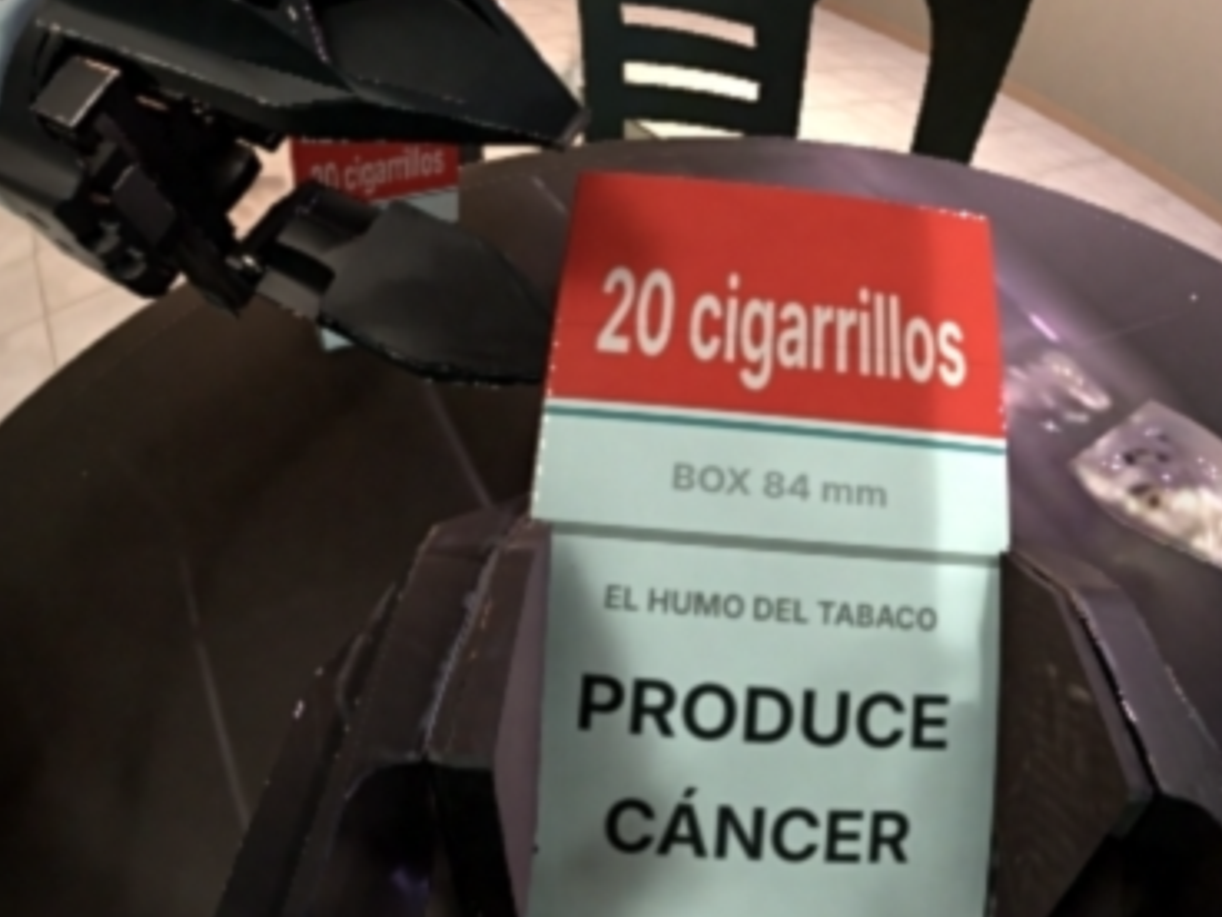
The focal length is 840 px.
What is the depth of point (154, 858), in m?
0.163
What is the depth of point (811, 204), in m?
0.102
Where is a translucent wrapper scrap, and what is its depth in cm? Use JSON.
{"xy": [1173, 466], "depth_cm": 30.1}
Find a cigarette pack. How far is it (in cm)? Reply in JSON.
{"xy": [785, 403], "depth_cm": 9.5}
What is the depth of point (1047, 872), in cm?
6.8
